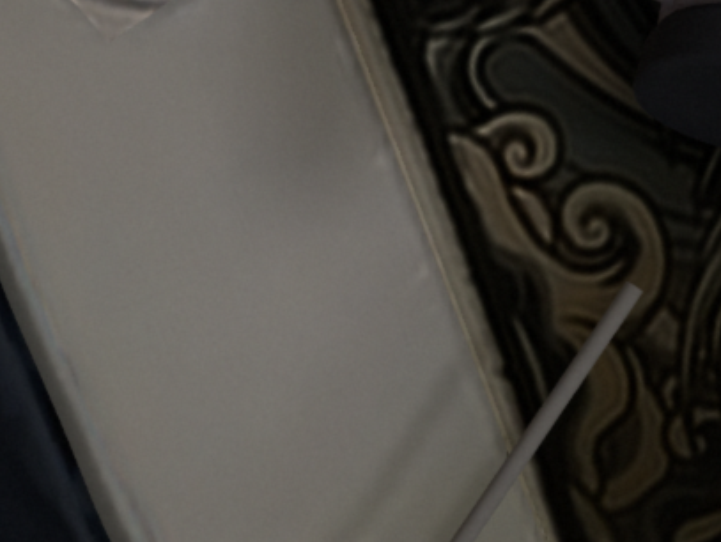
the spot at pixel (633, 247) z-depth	358 millimetres
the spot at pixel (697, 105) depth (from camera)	331 millimetres
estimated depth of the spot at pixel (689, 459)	359 millimetres
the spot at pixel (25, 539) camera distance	343 millimetres
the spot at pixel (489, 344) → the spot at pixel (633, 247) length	45 millimetres
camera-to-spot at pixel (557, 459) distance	358 millimetres
